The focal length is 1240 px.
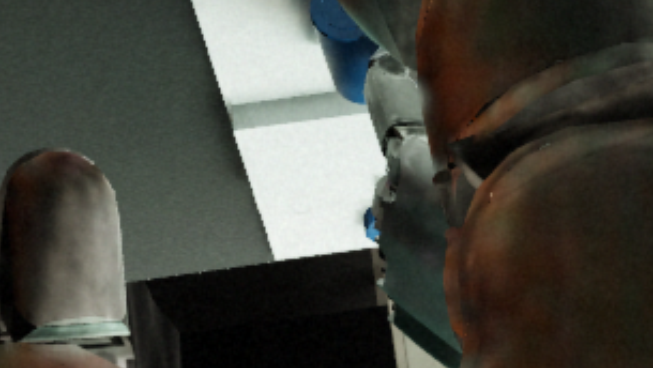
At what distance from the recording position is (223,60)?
0.566 m

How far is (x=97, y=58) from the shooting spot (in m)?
0.564

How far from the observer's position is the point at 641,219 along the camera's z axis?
6.6 cm

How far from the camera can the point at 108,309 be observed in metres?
0.149

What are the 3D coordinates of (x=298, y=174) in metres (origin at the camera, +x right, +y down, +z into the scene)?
(-0.014, -0.005, 0.652)

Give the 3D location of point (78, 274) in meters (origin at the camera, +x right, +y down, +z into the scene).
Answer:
(-0.029, 0.011, 0.146)

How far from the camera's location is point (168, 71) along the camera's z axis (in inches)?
22.90

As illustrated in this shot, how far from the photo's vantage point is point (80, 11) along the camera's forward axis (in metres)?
0.529

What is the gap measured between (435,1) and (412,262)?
36.1cm

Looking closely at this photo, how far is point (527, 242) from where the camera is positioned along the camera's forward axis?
69mm

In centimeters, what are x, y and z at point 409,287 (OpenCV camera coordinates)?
(3.1, 3.9, 46.5)

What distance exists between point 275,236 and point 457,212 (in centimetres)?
68.1

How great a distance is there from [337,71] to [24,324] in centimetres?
39.1

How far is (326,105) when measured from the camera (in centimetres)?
60.1

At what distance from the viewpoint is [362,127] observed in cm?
61.1
